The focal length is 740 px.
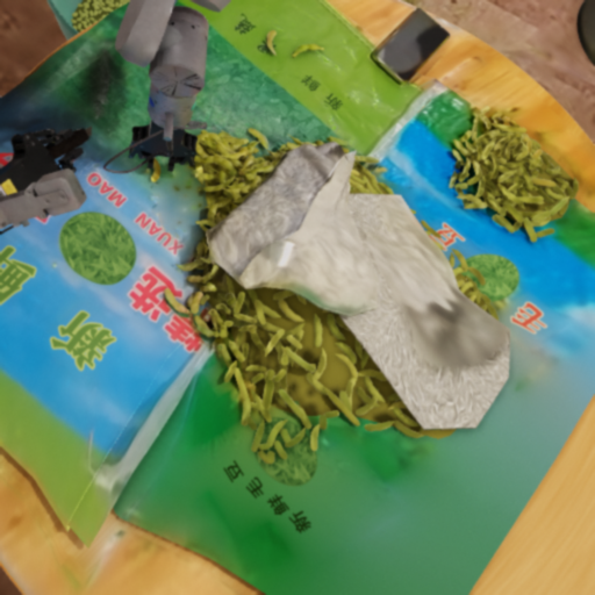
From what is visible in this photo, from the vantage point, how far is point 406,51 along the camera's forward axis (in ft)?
4.22

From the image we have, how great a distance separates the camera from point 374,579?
1006 millimetres

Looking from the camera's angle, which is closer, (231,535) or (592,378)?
(231,535)

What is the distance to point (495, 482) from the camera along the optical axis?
1.10m

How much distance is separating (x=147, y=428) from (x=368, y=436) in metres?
0.32

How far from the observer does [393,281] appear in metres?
1.06

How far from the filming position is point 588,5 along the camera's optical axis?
8.135 ft

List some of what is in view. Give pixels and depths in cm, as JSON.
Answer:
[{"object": "gray cloth", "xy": [420, 351], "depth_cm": 107.4}]

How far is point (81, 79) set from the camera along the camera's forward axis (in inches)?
43.99

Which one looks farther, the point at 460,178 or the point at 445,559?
the point at 460,178

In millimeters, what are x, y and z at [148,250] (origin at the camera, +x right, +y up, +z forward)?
(-215, 68, 1061)

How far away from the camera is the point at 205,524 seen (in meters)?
0.97

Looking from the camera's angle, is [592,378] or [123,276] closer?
[123,276]

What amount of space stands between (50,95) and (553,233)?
0.84m

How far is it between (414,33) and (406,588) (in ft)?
3.01

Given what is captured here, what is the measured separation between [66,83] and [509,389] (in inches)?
32.43

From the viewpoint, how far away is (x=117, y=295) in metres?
1.03

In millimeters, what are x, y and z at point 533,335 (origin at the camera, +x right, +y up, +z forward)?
(382, -61, 1192)
